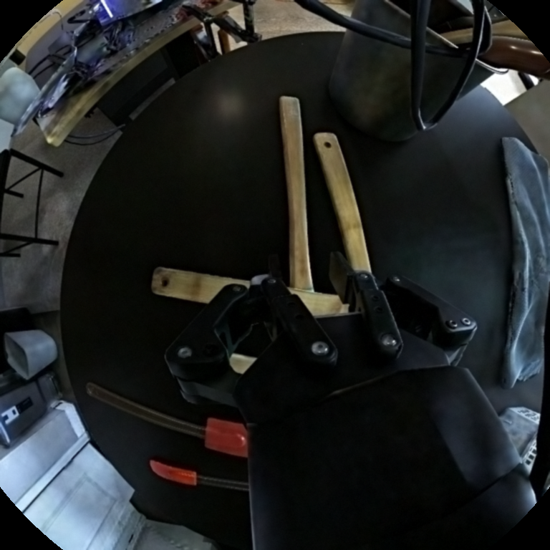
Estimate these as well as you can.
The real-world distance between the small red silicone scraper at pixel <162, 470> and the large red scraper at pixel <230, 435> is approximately 14.3 centimeters.
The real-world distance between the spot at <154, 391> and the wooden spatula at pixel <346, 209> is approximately 28.9 centimeters.
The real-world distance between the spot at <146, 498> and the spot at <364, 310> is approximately 48.2 centimeters.
